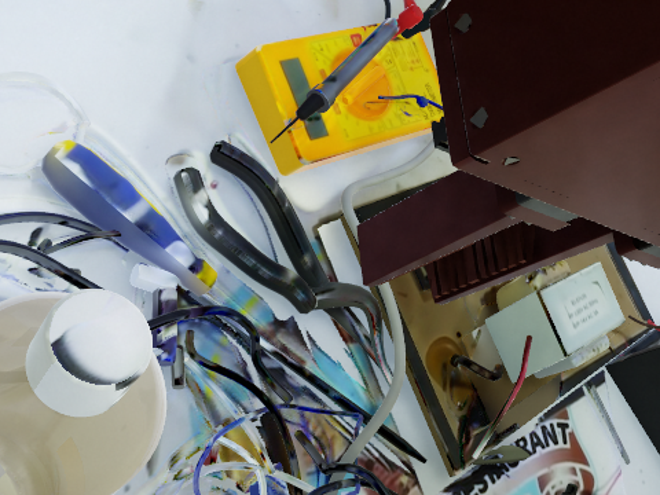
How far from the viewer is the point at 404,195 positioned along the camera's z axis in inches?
24.06

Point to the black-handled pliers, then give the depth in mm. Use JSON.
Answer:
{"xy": [325, 294], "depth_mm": 555}

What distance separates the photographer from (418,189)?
0.620m

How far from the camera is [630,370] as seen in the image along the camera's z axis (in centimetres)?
66.8

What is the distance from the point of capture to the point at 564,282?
1.932ft

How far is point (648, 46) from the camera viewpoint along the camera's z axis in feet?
0.703

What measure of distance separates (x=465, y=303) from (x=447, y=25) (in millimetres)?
368

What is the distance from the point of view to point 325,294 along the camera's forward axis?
55.5 cm

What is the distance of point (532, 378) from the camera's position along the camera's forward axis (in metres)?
0.624

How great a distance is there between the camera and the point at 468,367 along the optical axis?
0.575 metres

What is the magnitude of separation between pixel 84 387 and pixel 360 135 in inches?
13.62

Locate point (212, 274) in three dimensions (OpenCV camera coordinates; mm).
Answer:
(-58, 13, 514)

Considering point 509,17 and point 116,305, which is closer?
point 509,17

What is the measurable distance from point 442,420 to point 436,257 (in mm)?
256

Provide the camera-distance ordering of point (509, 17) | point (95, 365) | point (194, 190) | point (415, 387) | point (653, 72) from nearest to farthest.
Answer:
point (653, 72) → point (509, 17) → point (95, 365) → point (194, 190) → point (415, 387)

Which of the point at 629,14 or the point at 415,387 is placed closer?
the point at 629,14

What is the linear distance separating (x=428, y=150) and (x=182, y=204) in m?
0.182

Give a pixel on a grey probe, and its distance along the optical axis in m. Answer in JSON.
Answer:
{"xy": [378, 39], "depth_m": 0.600}

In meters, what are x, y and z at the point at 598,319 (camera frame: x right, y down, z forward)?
(0.154, 0.041, 0.595)

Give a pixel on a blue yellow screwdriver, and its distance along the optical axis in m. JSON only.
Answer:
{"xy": [91, 191], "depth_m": 0.486}
